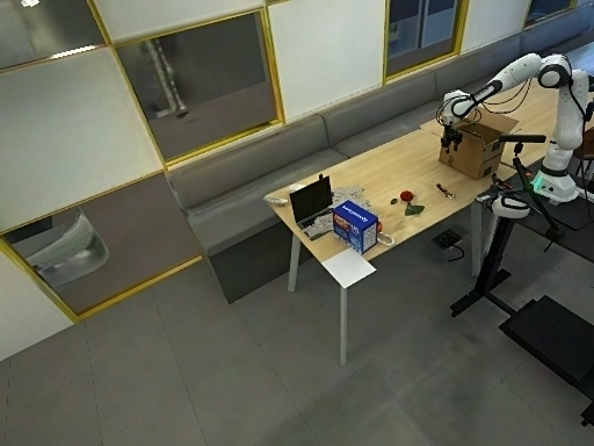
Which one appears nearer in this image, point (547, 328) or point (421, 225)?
point (421, 225)

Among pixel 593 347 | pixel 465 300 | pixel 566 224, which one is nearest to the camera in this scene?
pixel 566 224

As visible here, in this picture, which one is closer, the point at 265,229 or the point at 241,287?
the point at 265,229

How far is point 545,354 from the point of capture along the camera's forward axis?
215.3 cm

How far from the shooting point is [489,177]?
88.84 inches

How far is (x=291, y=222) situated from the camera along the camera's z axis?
7.076 ft

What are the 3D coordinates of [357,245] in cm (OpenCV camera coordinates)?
(33.4, 12.4, 185.3)

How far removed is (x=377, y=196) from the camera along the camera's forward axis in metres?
2.245

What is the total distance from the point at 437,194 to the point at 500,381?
1329 millimetres

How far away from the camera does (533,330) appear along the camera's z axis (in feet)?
7.486

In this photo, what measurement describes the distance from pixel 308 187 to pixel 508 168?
1399 mm

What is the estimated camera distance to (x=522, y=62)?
5.250 ft

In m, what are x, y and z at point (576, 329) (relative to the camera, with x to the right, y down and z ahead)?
(1.857, 0.707, 2.252)

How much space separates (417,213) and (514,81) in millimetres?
819

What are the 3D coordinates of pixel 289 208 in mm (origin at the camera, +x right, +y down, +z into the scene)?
(-51, -97, 2267)

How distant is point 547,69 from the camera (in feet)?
4.982

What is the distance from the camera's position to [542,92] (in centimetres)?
308.2

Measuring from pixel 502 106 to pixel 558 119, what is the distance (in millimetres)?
1517

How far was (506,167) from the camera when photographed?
2.309 metres

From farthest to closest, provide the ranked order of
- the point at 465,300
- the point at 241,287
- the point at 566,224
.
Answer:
the point at 241,287, the point at 465,300, the point at 566,224

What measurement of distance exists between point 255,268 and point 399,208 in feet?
4.598

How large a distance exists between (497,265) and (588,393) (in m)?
0.885

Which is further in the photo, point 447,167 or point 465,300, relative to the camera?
point 465,300
